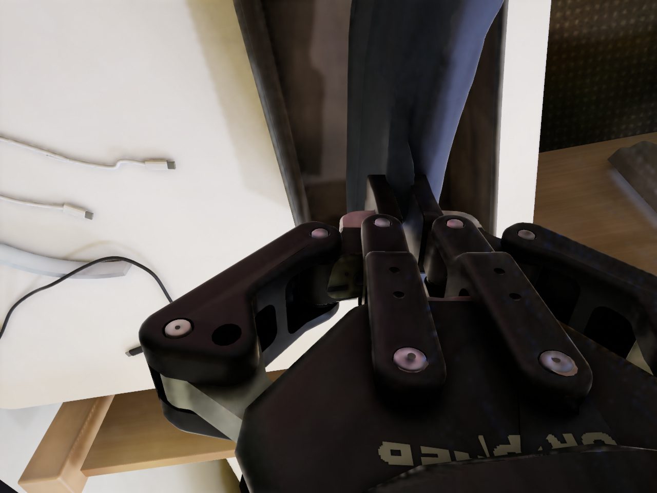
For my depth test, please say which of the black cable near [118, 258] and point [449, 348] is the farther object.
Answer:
the black cable near [118, 258]
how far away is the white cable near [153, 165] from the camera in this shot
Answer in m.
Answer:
around 0.409 m
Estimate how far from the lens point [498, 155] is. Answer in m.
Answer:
around 0.281 m
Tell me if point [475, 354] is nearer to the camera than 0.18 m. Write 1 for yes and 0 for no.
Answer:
1
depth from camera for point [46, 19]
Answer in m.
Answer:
around 0.347 m
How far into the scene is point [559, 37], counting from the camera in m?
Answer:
around 1.219 m
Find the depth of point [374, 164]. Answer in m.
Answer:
around 0.195 m
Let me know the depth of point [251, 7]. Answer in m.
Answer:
around 0.277 m
